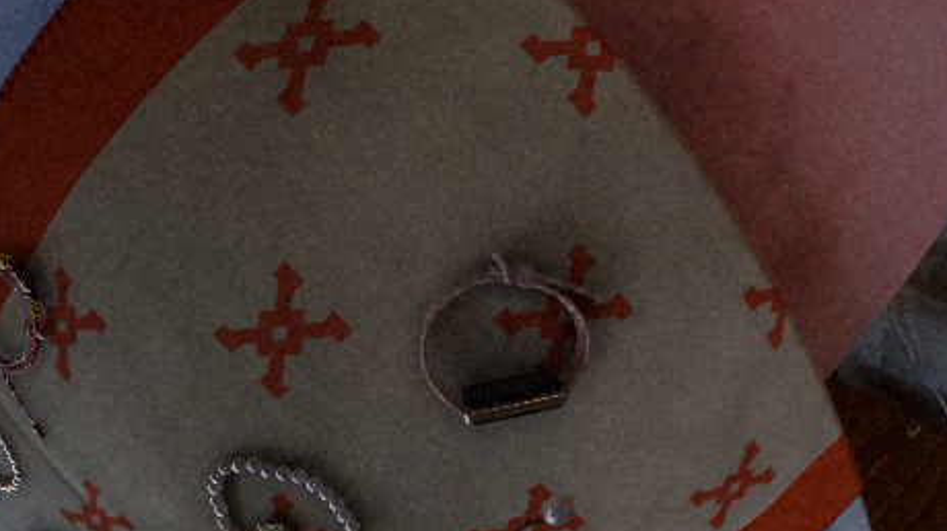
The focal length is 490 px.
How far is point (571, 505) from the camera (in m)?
0.110
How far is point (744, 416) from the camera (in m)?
0.215
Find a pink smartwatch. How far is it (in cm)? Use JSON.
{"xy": [552, 394], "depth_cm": 18.2}
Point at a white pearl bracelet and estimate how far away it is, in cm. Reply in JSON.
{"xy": [252, 466], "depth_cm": 20.0}
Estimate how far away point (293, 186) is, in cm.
18.4
